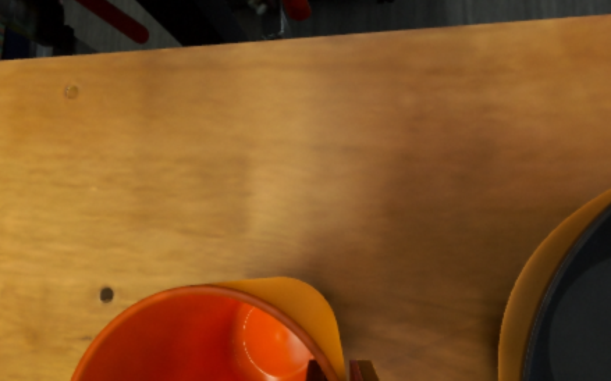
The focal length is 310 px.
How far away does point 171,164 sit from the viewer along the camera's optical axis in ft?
0.614

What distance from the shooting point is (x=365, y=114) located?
0.548 ft

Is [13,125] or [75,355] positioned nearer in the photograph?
[75,355]

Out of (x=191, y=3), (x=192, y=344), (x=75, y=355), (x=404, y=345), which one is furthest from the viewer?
(x=191, y=3)

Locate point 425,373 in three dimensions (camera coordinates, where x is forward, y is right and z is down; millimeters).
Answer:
(145, 59, 90)

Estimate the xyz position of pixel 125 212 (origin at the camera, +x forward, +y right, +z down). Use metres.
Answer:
(0.190, -0.107, 0.013)

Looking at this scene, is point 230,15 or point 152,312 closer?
point 152,312

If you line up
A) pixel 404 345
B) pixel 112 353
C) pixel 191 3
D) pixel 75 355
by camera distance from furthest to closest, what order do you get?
1. pixel 191 3
2. pixel 75 355
3. pixel 404 345
4. pixel 112 353

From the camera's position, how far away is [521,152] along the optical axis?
148 millimetres

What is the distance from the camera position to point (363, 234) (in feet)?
0.523

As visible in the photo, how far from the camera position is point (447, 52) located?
16.2cm

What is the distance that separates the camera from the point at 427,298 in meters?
0.149

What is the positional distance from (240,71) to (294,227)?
3.87 inches

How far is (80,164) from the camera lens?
200mm

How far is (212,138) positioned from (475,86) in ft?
0.486

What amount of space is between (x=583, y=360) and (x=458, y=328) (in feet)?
0.169

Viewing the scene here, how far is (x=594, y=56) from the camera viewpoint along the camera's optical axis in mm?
146

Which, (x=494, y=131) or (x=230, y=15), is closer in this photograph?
(x=494, y=131)

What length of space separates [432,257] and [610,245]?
75 mm

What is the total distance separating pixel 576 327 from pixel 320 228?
4.92 inches

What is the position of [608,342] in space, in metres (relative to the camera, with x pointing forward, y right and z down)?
(0.126, 0.133, 0.067)

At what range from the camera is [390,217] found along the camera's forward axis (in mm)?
158

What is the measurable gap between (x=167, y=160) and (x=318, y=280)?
0.373ft
